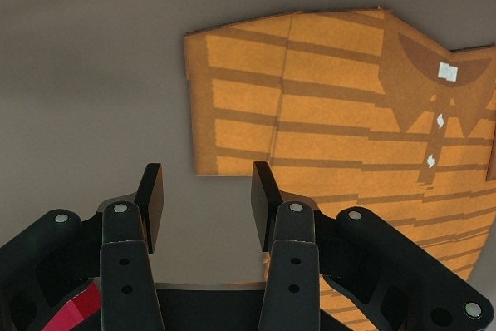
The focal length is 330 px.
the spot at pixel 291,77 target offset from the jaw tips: right: 0.056m, then up: 0.034m, then forward: 0.077m
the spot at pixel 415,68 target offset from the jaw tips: right: 0.158m, then up: 0.045m, then forward: 0.082m
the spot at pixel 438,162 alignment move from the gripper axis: right: 0.204m, then down: 0.034m
